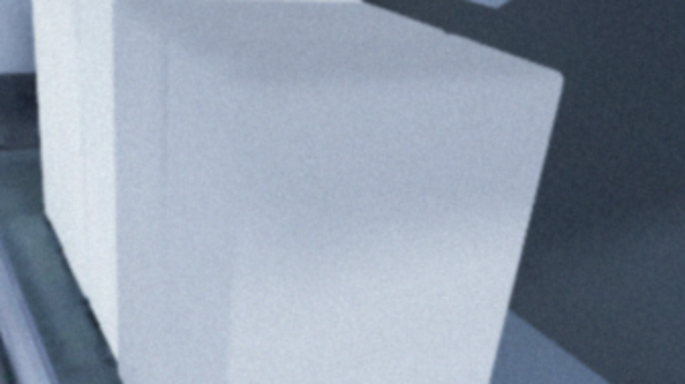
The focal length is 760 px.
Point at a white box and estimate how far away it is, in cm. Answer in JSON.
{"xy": [383, 326], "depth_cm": 28.8}
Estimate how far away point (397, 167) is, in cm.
25.7
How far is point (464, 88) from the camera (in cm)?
25.7
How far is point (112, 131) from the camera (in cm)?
35.6
